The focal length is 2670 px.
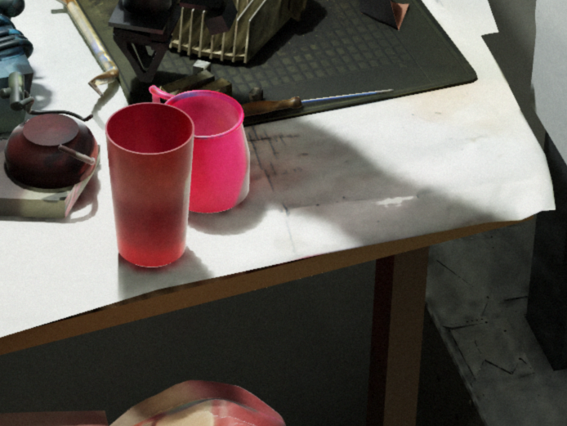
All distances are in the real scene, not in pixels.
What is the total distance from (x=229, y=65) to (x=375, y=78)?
178 millimetres

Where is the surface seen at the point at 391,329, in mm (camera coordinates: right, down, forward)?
(128, 138, 3168)

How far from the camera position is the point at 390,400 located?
10.625 feet

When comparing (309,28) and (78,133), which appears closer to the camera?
(78,133)

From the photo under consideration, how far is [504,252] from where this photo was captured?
3777 mm

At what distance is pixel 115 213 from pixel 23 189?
0.146 metres

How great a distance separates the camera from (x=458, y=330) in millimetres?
3641

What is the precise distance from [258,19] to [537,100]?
1.352 ft

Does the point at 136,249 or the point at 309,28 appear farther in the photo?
the point at 309,28

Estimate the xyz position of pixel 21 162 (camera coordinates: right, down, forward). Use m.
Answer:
(-0.294, -0.057, 3.008)

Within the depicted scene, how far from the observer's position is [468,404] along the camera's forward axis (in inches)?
139.68

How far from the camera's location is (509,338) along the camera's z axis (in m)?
3.625

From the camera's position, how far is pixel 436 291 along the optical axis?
12.156 feet

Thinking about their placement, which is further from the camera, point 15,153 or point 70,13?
point 70,13

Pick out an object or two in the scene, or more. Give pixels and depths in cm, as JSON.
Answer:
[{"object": "dark maroon rounded container", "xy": [46, 187], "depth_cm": 301.3}, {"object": "red container", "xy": [152, 228], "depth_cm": 290.3}]

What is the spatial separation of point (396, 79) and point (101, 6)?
1.291 feet

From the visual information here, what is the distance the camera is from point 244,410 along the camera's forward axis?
2907 mm

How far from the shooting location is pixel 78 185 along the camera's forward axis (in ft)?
9.955
